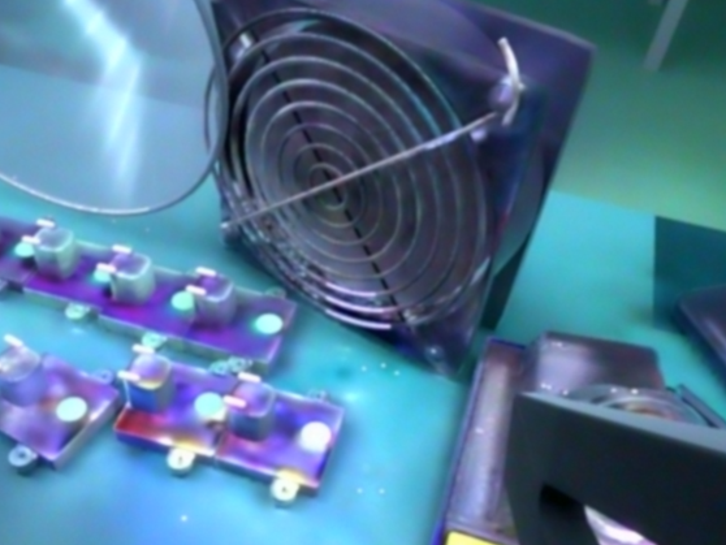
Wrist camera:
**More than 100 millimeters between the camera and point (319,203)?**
yes

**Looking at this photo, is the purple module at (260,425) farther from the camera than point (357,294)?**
no

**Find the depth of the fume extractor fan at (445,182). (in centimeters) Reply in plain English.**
The z-distance from the camera to the fume extractor fan at (445,182) is 24.8 centimeters.

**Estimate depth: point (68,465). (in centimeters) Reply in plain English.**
The estimated depth of point (68,465) from the camera is 23.6 centimeters.

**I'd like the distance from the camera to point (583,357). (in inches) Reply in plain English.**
The camera sees point (583,357) at a depth of 10.0 inches.

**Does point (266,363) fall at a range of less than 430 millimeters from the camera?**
yes

